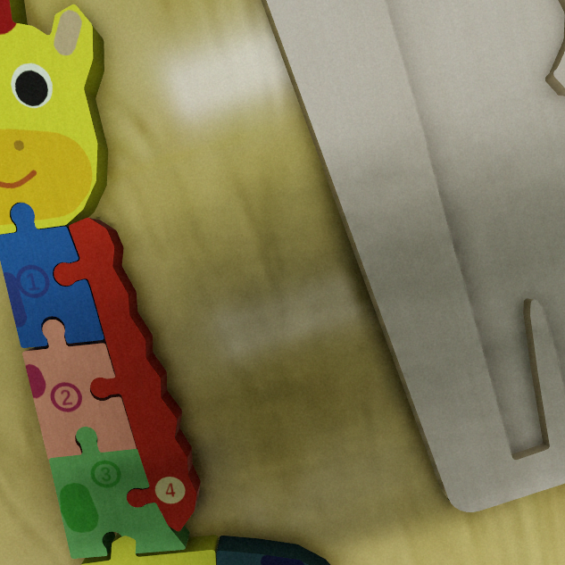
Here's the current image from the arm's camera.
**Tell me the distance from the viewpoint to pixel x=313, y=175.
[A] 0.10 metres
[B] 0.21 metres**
A

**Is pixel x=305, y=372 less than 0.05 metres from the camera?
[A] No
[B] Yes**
A

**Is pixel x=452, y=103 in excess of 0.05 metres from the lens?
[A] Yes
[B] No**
A

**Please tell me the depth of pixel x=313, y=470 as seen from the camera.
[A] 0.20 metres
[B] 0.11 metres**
B

